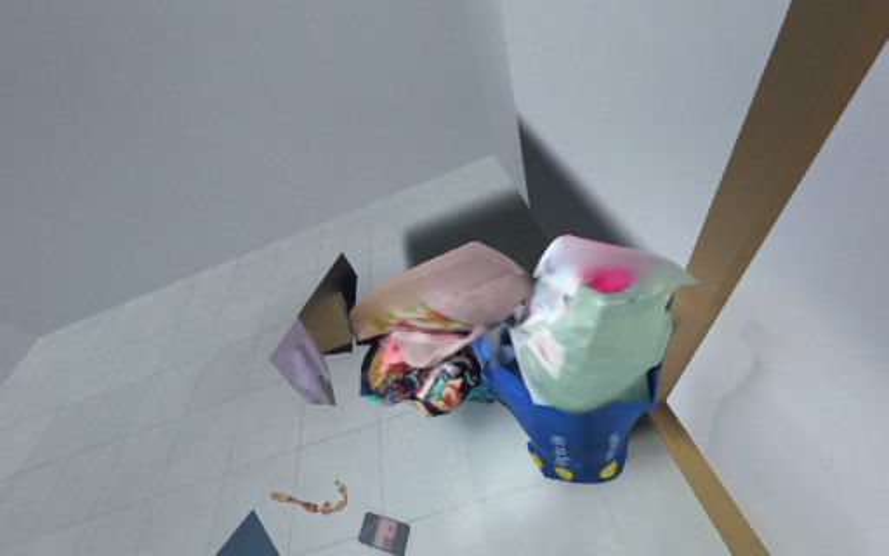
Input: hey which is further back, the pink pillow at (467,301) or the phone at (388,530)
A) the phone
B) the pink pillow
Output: A
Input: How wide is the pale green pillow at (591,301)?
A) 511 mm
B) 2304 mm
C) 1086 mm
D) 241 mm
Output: D
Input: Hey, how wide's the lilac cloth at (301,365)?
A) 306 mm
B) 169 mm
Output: B
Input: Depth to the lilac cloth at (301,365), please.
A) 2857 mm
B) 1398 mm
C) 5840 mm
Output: B
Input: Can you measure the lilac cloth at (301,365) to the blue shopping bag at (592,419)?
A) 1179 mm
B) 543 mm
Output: A
